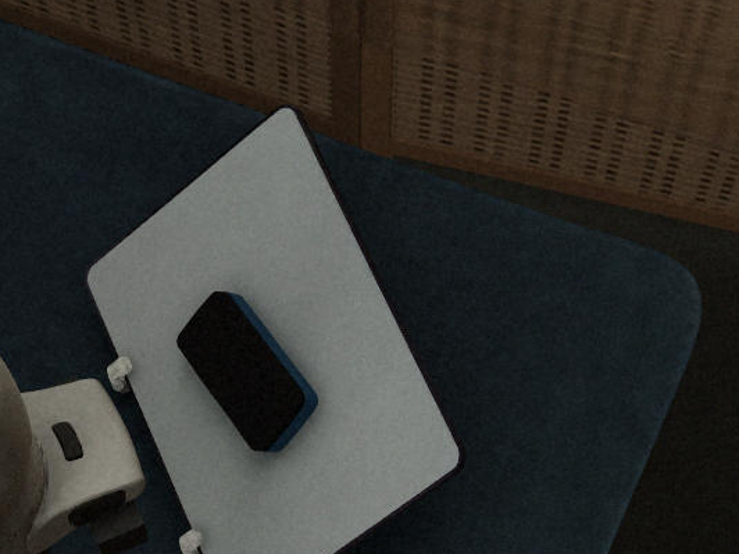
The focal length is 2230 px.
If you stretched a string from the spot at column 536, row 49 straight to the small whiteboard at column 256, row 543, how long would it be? approx. 2.8 ft
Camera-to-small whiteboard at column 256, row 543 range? approx. 5.0 ft
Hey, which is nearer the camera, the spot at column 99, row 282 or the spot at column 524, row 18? the spot at column 99, row 282
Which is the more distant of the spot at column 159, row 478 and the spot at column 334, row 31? the spot at column 334, row 31
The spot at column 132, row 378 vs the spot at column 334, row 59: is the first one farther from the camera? no
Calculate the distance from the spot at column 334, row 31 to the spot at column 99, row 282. approx. 2.4 ft
